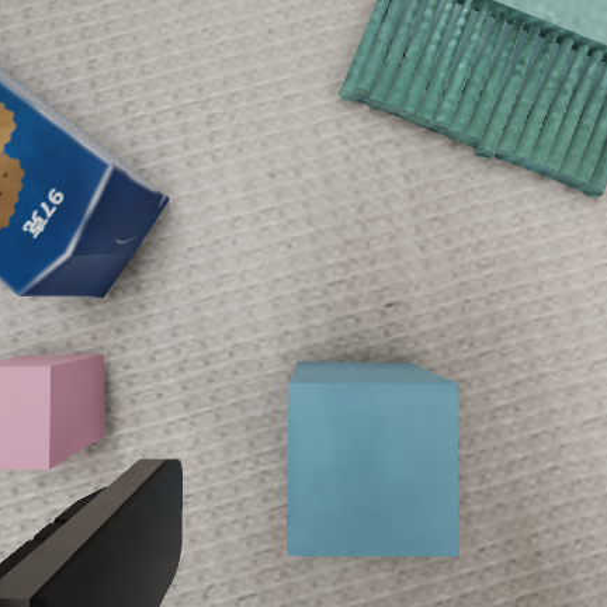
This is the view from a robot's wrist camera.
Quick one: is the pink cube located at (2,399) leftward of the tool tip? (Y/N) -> Y
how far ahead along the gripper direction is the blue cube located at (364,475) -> about 0.031 m
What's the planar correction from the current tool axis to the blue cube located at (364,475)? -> left 0.002 m, down 0.010 m
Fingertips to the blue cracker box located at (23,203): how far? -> about 0.140 m
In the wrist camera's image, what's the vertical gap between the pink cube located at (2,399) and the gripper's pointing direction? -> up 0.008 m
